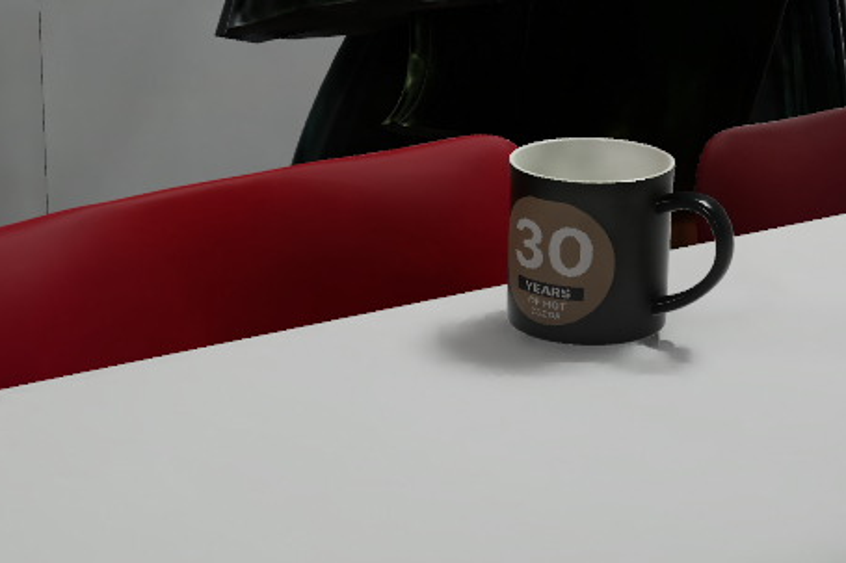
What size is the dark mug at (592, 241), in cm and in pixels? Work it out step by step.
True size ~ 12.1 cm
Edges: (507, 240), (734, 243)
Size in the image = sqrt((734 - 507)**2 + (243 - 240)**2) = 227 px
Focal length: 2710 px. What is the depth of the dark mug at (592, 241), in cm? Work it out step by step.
Distance = focal length * true size / size in the image = 2710 * 12.1 / 227 = 144.5 cm
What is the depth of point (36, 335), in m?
1.518
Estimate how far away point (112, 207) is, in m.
1.597
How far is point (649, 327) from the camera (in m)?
1.447
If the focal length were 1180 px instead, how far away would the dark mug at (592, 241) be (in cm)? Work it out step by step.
Distance = focal length * true size / size in the image = 1180 * 12.1 / 227 = 62.9 cm
